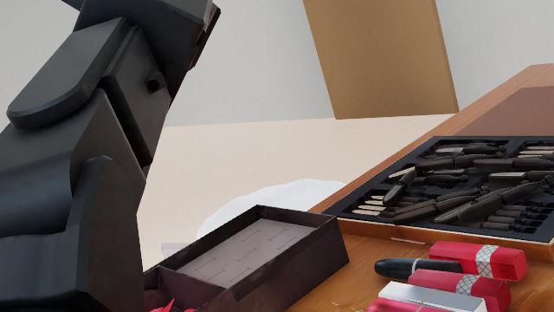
I want to know how far the open dark brown box located at (164, 281) is from the camera. (in inches) No need to be exact.
=> 23 in
Distance of the spot at (472, 204) from the lens, in inches? No need to be exact.
=> 22 in
I need to know: is the silver square lipstick located at (465, 305) nearer the camera than the spot at (539, 113) is?
=> Yes
Using depth, how far is the silver square lipstick located at (465, 305) from the open dark brown box located at (164, 281), in inches? No need to be exact.
=> 11 in
Tell me how far into the scene the spot at (118, 302) sits, measured from the camera. (in inches) No need to be exact.
=> 10 in
